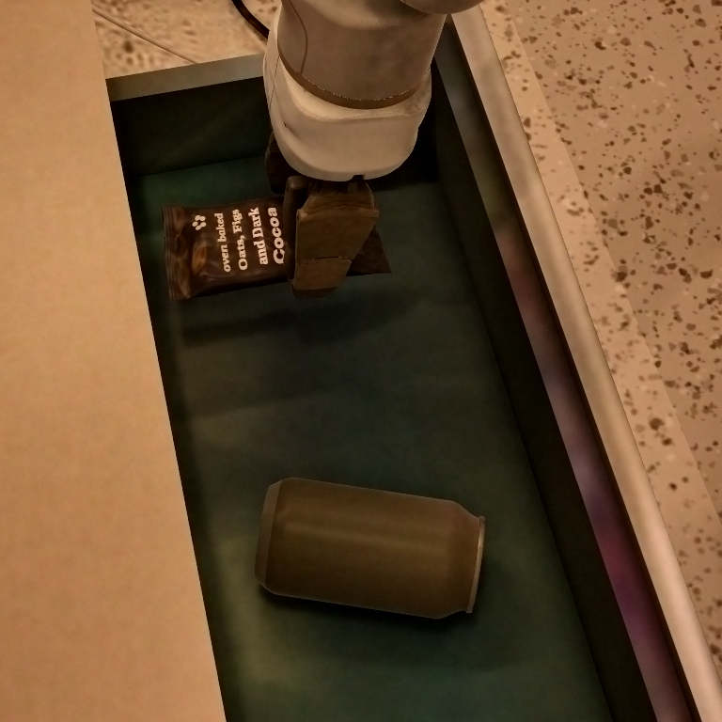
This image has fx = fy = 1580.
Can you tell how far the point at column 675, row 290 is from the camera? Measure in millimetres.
1771

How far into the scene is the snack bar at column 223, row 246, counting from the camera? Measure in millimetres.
922

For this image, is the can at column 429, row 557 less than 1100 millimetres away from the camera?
yes

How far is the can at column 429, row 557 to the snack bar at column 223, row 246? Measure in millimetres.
219

